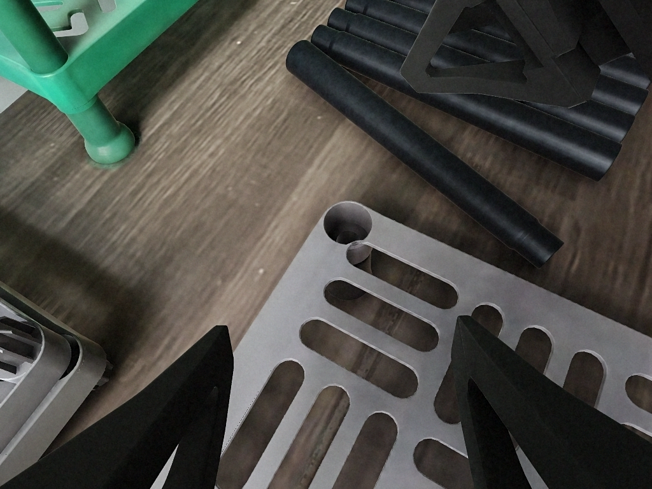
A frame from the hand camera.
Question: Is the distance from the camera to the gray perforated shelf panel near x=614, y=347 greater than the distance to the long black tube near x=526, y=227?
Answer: No.

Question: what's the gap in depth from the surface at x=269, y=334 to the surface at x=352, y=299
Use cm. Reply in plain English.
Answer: It's 6.9 centimetres farther away.

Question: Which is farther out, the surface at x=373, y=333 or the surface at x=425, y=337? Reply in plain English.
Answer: the surface at x=425, y=337

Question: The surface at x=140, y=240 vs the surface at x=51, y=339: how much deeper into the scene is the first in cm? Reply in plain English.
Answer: I'd say 8.2 centimetres.

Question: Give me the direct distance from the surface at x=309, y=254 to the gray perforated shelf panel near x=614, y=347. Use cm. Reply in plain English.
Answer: Approximately 12.2 centimetres.

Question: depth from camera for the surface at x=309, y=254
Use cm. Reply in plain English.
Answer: That's 19.2 centimetres.

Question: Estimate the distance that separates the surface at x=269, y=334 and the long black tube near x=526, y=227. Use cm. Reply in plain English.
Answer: It comes to 14.9 centimetres.

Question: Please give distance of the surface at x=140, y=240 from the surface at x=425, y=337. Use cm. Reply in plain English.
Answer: It comes to 17.4 centimetres.

